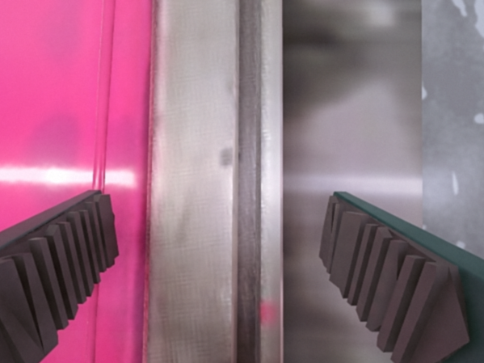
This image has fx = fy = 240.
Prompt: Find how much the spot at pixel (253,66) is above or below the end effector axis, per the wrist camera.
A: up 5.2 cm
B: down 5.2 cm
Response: A

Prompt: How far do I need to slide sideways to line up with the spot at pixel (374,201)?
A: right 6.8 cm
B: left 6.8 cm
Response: A

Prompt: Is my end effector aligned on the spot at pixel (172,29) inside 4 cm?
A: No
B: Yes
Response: A

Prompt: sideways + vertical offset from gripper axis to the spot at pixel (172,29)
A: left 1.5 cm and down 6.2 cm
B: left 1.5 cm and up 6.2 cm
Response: B

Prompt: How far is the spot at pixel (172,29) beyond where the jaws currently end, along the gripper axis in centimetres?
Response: 2.0 cm

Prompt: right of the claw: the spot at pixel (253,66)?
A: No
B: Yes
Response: B

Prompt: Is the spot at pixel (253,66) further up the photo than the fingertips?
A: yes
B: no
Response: A

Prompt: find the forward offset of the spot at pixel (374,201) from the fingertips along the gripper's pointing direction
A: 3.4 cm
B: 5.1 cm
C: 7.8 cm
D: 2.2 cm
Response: D

